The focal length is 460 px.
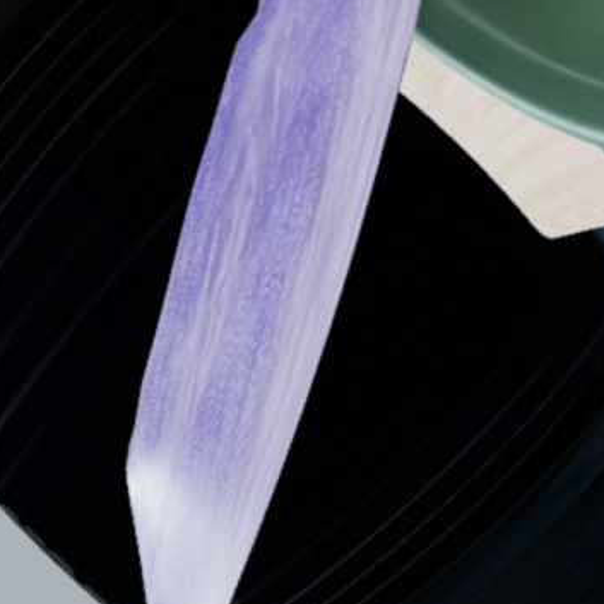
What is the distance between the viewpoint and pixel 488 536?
138.1 centimetres

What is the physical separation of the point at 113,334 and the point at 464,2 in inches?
53.73

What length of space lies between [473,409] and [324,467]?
521mm

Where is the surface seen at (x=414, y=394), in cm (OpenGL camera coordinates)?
(35.5, -27.1, -138.7)

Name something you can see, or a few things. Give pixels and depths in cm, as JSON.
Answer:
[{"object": "thin purple sheet", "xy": [286, 194], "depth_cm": 4.3}]

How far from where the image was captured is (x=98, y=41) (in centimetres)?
151.1

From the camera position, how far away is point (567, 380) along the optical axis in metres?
1.482

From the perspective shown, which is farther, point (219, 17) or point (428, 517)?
point (219, 17)

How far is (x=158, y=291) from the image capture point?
134.8 centimetres

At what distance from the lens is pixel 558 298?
1404mm

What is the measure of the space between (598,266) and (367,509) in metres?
1.169

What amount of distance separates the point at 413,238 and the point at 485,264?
0.817ft

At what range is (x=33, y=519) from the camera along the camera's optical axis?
4.308ft

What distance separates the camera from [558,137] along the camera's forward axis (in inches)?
16.81

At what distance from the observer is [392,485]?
4.533 ft

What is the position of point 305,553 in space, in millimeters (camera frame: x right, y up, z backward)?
(35, -814, -1353)

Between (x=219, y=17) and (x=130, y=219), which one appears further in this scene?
(x=219, y=17)
